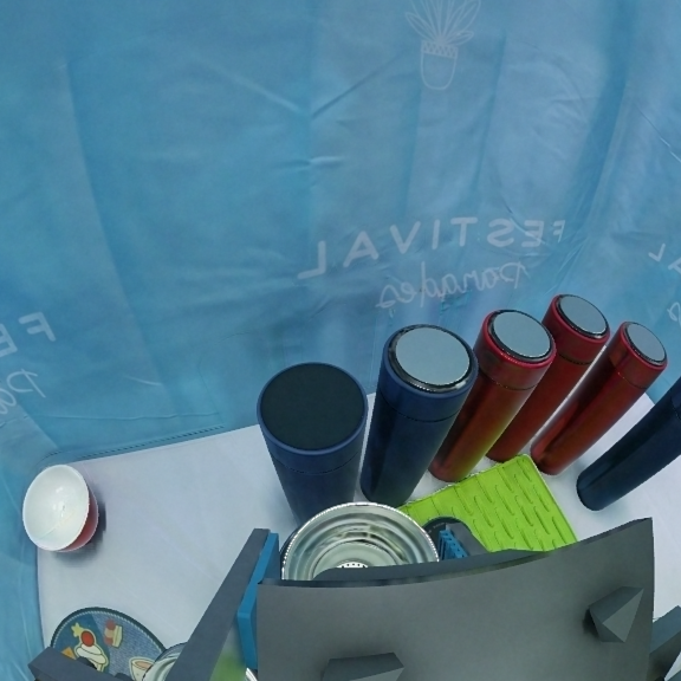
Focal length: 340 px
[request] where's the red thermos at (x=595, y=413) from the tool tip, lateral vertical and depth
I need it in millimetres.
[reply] Right by 257 mm, up by 18 mm, forward by 164 mm
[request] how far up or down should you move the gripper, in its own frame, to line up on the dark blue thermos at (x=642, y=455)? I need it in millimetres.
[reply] Down by 30 mm
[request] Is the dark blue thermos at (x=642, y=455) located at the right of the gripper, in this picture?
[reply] Yes
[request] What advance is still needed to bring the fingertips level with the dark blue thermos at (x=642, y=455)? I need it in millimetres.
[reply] 133 mm
